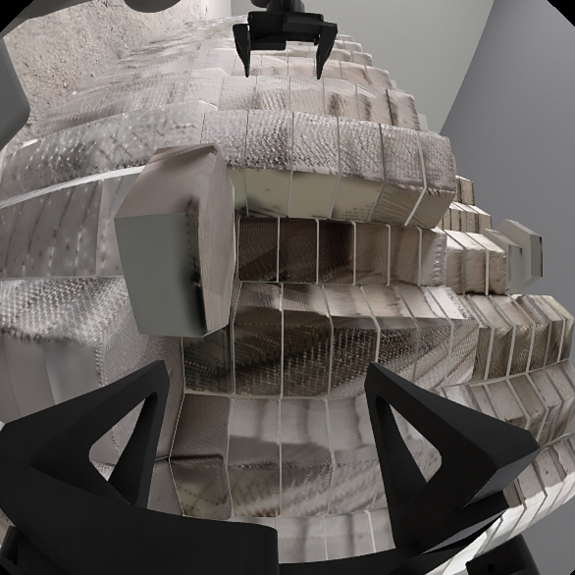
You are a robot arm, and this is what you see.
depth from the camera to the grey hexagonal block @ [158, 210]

The range from the camera to the grey hexagonal block @ [158, 210] is 18.8 cm.

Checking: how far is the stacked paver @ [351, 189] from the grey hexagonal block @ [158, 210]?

Measured point to point, the stacked paver @ [351, 189] and the grey hexagonal block @ [158, 210] are 32.5 cm apart.

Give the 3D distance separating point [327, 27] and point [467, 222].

The segment joining point [327, 27] and point [467, 222] has a length of 84.7 cm.

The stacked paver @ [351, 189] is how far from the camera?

In camera coordinates, the stacked paver @ [351, 189] has a depth of 42.0 cm.

